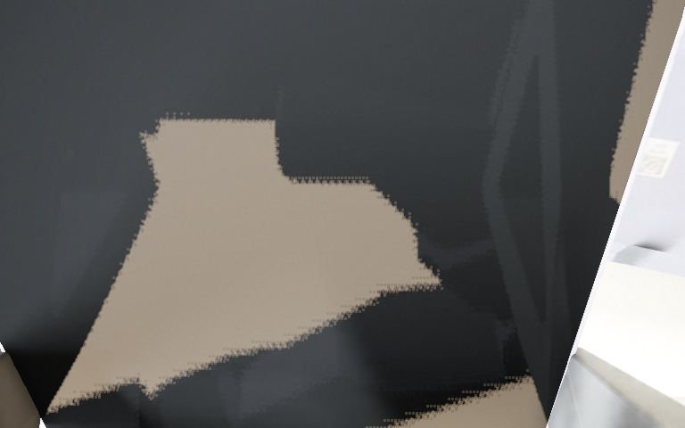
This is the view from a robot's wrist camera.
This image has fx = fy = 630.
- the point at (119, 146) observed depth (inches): 2.5
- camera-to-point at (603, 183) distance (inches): 2.6
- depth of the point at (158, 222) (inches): 2.8
